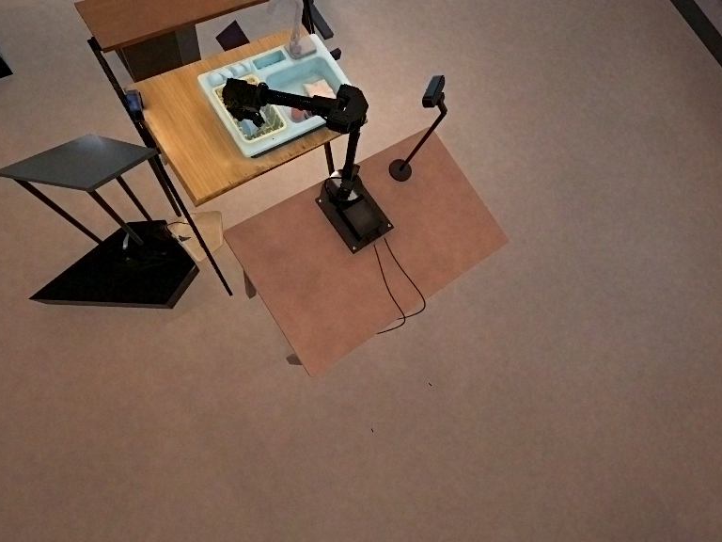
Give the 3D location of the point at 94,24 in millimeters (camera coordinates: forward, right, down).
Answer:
(955, -699, -646)

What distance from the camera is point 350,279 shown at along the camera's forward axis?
1.093 metres

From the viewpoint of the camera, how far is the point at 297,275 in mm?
1054

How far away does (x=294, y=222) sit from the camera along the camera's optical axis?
3.566 feet

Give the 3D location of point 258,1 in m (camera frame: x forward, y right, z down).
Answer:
(1.111, -0.307, -0.803)

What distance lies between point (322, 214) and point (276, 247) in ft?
0.568

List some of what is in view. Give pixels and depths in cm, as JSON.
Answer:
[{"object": "yellow dish rack", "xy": [219, 90], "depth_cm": 99.8}]

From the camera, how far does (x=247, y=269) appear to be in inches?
40.15

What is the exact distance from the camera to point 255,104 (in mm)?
821

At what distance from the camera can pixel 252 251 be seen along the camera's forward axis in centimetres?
103.4

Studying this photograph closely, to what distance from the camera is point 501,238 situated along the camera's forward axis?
126.6 centimetres

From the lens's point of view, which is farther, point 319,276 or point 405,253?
point 405,253

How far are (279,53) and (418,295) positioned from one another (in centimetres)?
82.1

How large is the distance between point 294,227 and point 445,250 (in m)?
0.473

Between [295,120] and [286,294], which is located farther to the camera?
[295,120]

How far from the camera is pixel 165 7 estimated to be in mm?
1021

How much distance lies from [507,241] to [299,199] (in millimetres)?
690
